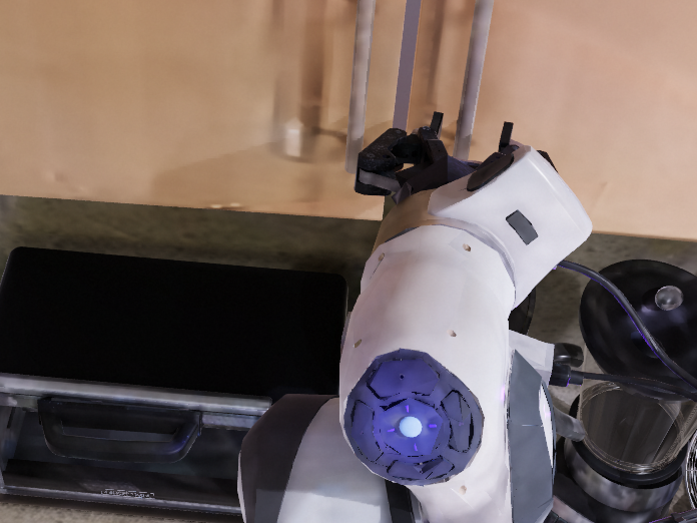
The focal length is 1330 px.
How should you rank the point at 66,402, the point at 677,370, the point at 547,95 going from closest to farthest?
the point at 677,370 < the point at 547,95 < the point at 66,402

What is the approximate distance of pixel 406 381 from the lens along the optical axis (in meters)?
0.642

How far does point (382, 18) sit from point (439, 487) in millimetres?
369

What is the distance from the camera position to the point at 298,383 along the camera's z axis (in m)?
1.409

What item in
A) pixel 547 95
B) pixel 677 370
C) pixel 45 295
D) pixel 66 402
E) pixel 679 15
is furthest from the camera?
pixel 45 295

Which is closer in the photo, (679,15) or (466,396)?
(466,396)

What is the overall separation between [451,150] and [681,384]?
1.329ft

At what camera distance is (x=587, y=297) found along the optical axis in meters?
1.326

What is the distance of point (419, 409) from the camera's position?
645 millimetres

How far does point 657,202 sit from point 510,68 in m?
0.181

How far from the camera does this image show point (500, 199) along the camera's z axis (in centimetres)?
74.3

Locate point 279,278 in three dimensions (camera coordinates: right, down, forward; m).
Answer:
(-0.078, 0.019, 1.505)

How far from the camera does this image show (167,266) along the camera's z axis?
1.508 m

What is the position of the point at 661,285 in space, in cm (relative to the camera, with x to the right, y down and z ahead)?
(32.0, 2.4, 135.0)

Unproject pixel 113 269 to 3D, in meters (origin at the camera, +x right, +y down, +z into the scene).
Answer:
(-0.264, 0.009, 1.501)

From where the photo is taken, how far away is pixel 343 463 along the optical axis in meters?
0.725

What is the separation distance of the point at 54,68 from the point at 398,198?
0.934ft

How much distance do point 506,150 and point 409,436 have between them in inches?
12.16

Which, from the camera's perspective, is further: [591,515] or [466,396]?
[591,515]

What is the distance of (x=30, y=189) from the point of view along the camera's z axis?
3.451 ft

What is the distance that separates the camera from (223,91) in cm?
96.7

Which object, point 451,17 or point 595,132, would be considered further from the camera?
point 595,132

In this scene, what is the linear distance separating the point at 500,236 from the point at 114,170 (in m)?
0.392
